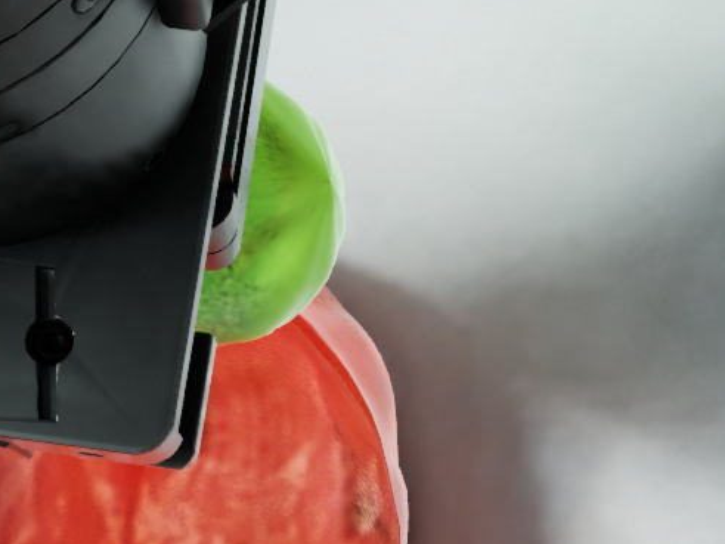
Measure the straight-line distance from the surface at x=267, y=377 to the surface at x=166, y=175. (in inches) No need to be exact.
=> 10 inches
What's the 3D distance the surface at x=718, y=85 to the surface at x=129, y=268, in inches? No need to be exact.
=> 9 inches
Please report the distance between the lens and the surface at x=436, y=98. (in inches) No need to be exact.
=> 16 inches
Using depth, how far is the surface at x=436, y=98 from the surface at x=262, y=139, in inches? No need to be exact.
=> 8 inches
Is the surface at x=129, y=268 set back farther from the camera than the surface at x=262, y=139? True or false?
=> false
Find which of the surface at x=166, y=175 and the surface at x=267, y=377 lies farther from the camera.
=> the surface at x=267, y=377
